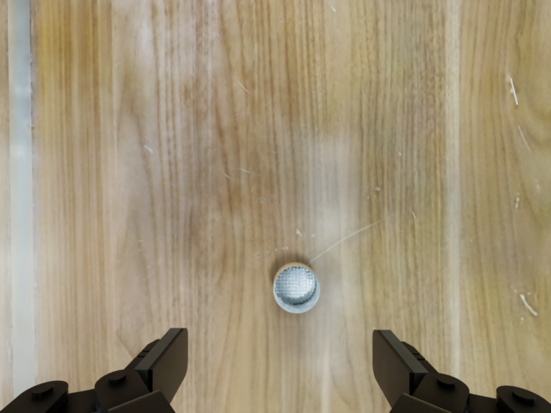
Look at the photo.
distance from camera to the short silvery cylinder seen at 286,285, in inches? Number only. 9.2
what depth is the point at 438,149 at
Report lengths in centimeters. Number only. 23.5
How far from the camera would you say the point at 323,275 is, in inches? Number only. 9.2
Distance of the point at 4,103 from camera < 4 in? No
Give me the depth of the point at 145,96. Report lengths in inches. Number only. 9.3
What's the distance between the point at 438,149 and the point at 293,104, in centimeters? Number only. 12.4
